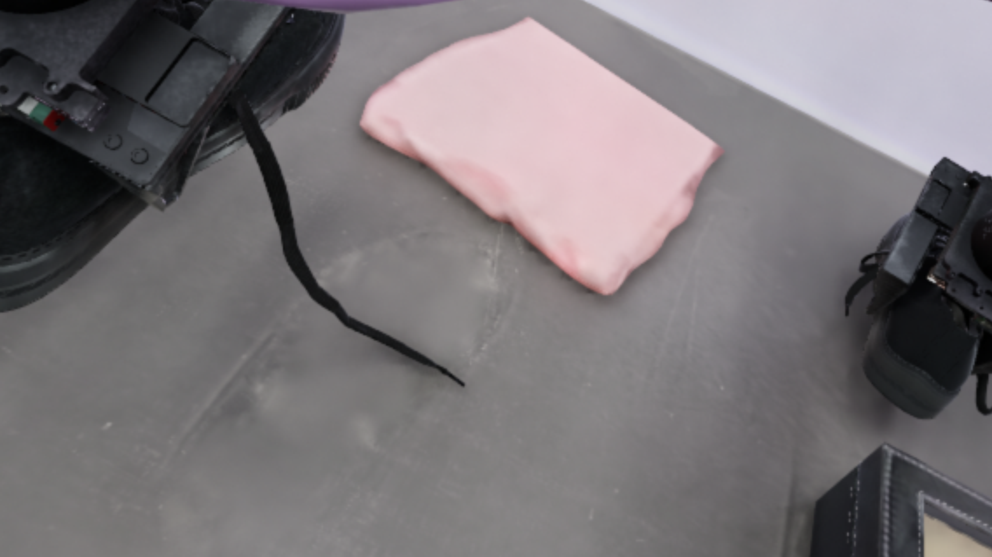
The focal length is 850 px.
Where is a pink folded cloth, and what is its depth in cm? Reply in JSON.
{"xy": [624, 177], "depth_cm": 69.3}
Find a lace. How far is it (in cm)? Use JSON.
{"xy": [252, 138], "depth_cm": 37.1}
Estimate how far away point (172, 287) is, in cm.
48.8
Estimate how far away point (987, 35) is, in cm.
85.9
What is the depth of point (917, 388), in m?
0.559
